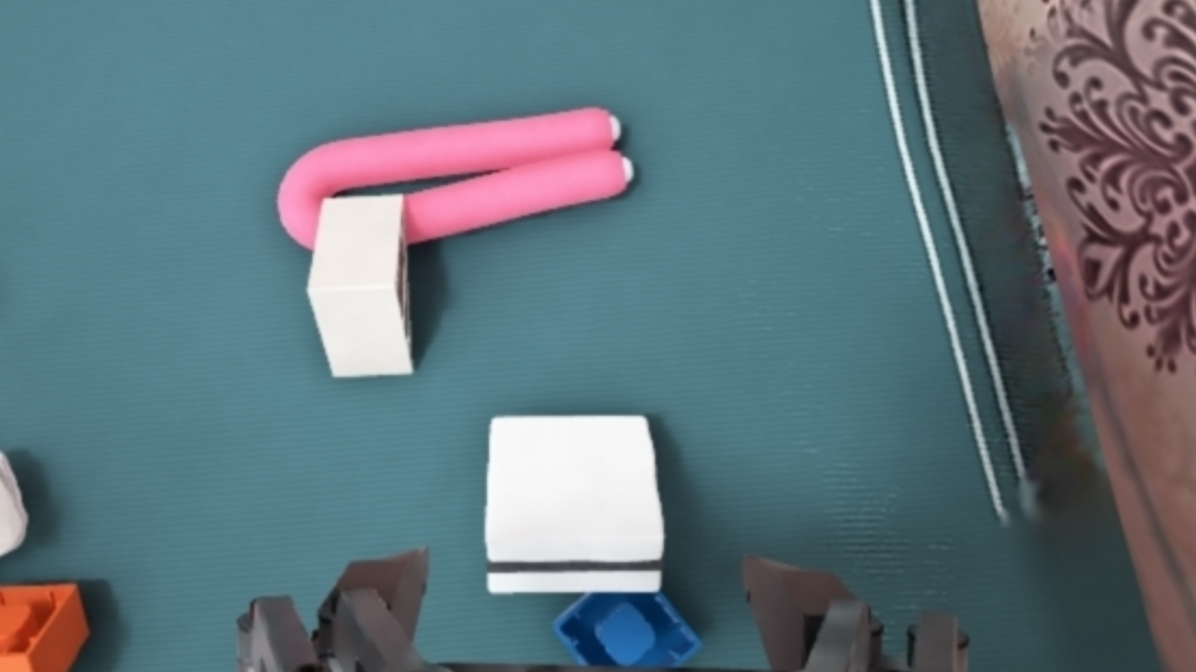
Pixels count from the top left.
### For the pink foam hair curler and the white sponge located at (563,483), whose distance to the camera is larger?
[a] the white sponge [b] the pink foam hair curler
b

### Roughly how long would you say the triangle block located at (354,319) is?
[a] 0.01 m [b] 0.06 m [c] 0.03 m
b

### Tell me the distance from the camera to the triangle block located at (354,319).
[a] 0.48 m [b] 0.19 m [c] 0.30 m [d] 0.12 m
c

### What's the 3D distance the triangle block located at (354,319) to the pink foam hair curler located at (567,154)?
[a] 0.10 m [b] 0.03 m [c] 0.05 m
a

